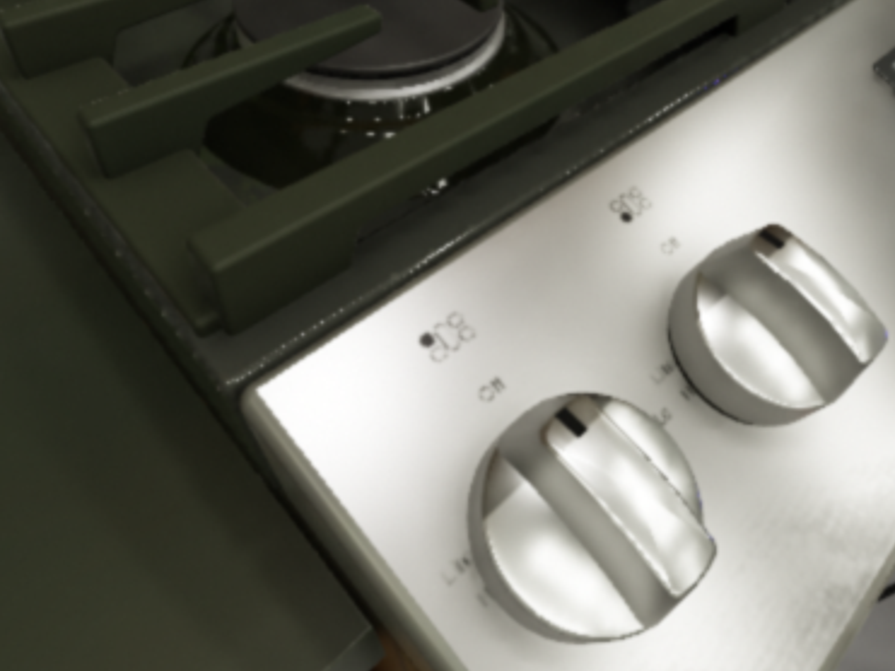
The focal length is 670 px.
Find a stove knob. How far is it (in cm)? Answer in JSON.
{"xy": [565, 512], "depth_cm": 13.1}
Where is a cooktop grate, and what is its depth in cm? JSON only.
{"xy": [104, 121], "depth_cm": 17.2}
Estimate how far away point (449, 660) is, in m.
0.14
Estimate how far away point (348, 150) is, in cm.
25.8
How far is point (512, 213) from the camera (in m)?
0.20
